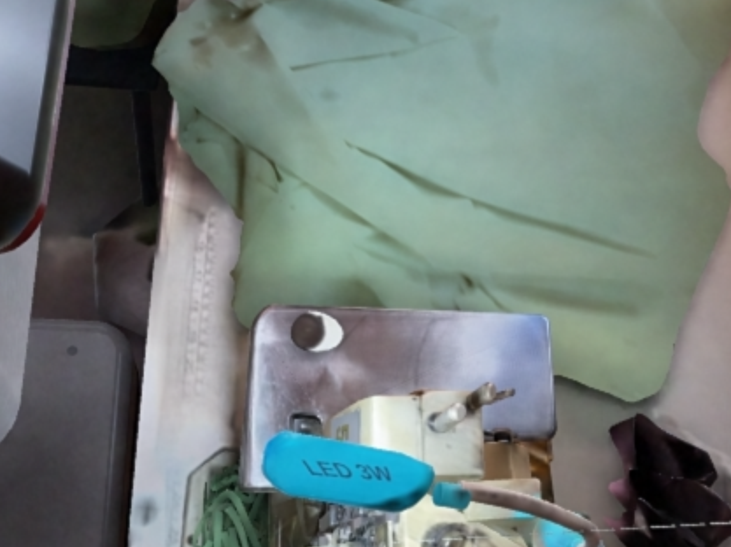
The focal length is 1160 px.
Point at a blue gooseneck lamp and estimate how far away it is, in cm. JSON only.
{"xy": [353, 486], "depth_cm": 53.6}
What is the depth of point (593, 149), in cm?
99.4
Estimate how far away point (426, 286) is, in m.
0.92
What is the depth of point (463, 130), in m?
0.98
